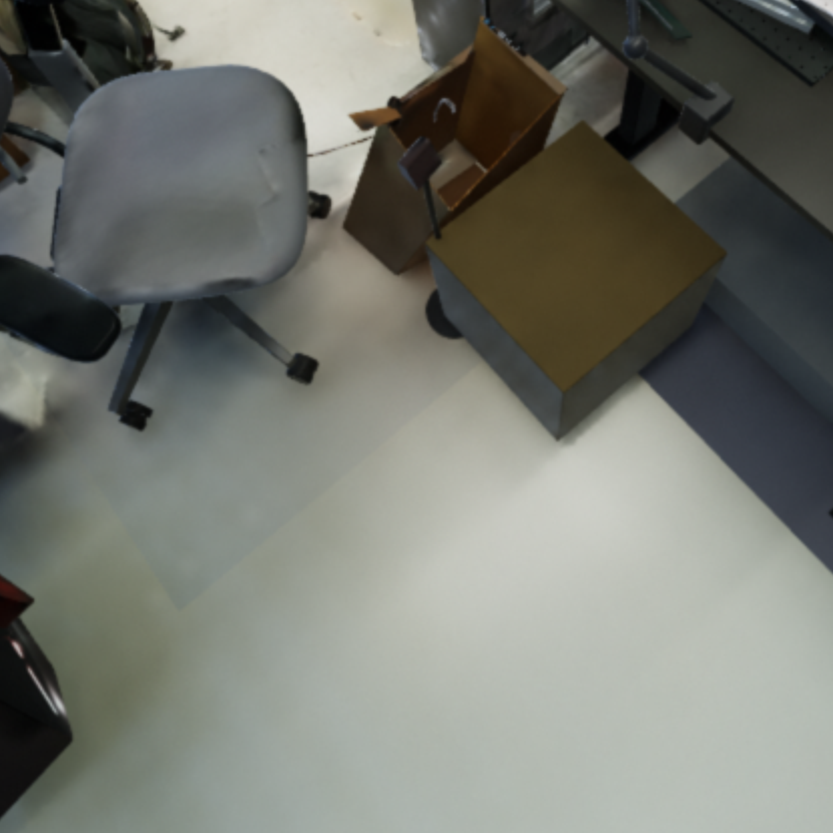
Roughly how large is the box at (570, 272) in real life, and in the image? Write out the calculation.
Actual size ≈ 51.9 cm
Edges: (478, 353), (663, 192)
Apparent size = √((663 - 478)² + (353 - 192)²) = 245 px
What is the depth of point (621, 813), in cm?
159.3
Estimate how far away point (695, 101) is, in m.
1.304
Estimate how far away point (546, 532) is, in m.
1.792
